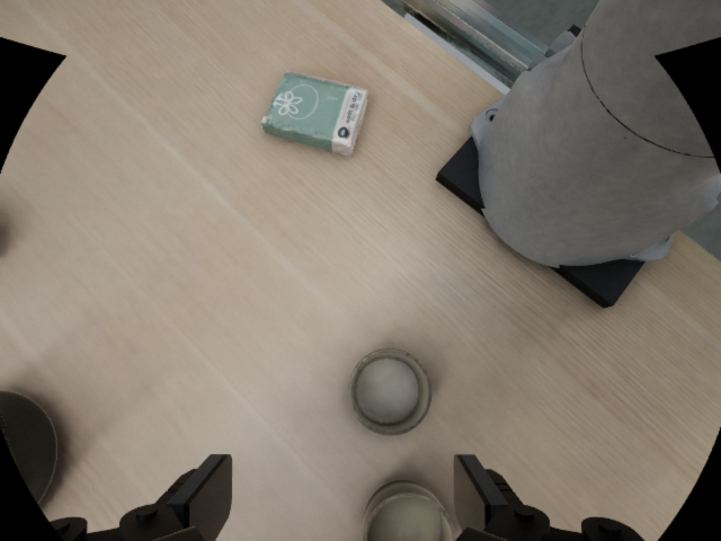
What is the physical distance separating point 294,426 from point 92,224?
9.30 inches

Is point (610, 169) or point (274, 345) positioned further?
point (274, 345)

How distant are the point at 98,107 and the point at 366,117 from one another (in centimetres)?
24.4

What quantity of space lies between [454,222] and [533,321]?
0.101 metres

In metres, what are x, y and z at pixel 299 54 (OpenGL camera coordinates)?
(-0.058, 0.204, -0.392)

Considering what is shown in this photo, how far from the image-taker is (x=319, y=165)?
362 millimetres

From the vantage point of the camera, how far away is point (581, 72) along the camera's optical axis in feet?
0.698

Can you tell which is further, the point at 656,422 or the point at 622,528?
the point at 656,422

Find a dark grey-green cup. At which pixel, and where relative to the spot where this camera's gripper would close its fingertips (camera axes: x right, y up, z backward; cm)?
(376, 395), offset (1.9, -1.6, -15.5)

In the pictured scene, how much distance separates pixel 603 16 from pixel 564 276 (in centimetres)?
19.2

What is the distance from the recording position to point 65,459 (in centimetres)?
29.9

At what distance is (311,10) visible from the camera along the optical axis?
406mm

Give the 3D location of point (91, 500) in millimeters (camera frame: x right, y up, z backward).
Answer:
(-190, -162, -292)

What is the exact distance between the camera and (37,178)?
357mm

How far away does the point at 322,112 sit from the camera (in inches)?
13.88

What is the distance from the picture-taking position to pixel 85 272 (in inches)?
13.21

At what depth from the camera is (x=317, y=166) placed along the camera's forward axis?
362mm

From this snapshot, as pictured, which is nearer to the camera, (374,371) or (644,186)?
(644,186)
